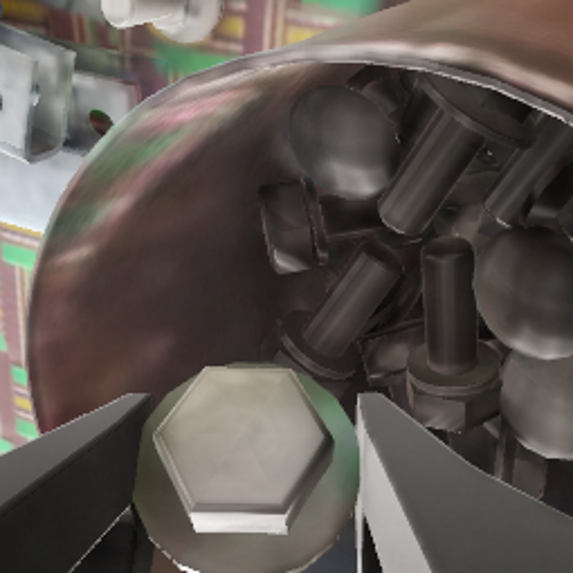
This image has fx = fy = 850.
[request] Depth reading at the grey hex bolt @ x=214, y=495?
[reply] The grey hex bolt @ x=214, y=495 sits about 8.2 cm away.
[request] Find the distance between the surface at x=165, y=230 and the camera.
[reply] Maybe 15.5 cm.
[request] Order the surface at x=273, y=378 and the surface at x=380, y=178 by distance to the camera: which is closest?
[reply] The surface at x=273, y=378 sits closer.
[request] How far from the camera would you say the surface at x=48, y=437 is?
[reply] I'd say 7.8 cm.
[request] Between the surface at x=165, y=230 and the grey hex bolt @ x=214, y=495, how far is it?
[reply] Around 8.1 cm, point to point.
